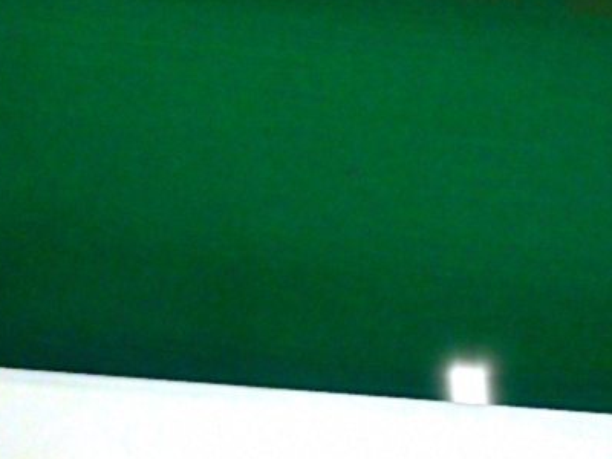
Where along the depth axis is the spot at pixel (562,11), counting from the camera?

roughly 486 mm

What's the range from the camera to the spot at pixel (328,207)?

roughly 389 mm

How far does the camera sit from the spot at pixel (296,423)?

roughly 323 mm

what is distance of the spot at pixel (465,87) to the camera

roughly 443 mm

